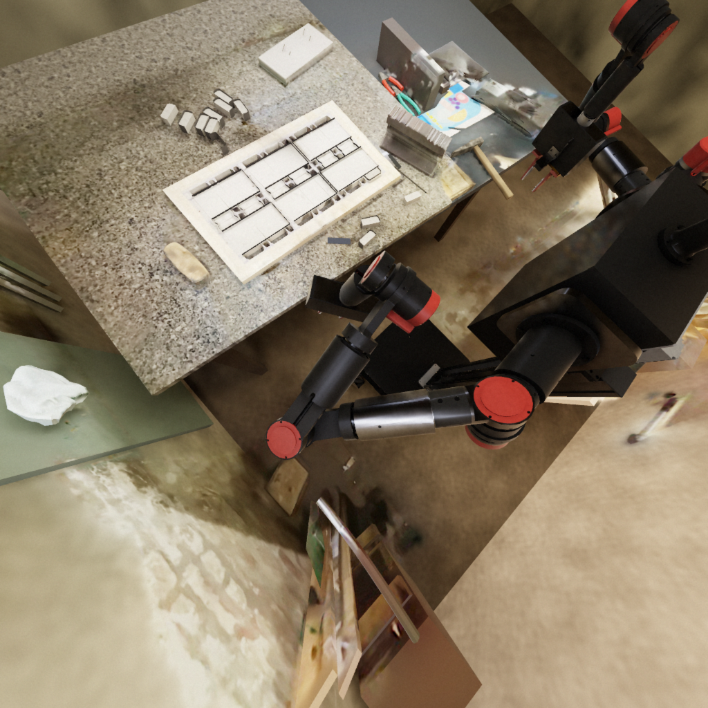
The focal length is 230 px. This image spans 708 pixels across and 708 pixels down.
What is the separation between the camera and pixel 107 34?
0.822 m

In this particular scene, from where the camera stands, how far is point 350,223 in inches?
31.92

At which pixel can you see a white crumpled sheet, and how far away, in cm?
(41,406), 54.4 cm

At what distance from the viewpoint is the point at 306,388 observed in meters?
0.312

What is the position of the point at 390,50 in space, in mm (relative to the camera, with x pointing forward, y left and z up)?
(930, -150, 1250)

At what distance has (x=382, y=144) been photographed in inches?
34.57

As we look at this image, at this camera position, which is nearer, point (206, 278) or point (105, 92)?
point (206, 278)

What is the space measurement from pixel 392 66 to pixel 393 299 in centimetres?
134.2

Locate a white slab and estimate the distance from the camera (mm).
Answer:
[305,54], 898 mm

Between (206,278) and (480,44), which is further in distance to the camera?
(480,44)

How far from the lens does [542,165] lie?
25.49 inches

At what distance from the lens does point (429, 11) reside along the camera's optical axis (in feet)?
3.602

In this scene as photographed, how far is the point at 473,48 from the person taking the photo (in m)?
1.090

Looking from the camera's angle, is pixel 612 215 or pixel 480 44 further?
pixel 480 44

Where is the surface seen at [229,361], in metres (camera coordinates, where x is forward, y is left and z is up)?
(1.009, 0.558, -0.032)

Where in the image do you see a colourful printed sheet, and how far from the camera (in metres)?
(456, 109), 1.000 metres

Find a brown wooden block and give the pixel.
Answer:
(287, 486)

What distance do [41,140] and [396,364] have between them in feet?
5.325

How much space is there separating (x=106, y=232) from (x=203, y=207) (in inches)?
11.70

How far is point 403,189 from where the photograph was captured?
86.6 centimetres

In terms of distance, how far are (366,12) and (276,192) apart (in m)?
1.107

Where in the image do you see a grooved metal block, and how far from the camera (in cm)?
[417, 138], 82.1 cm
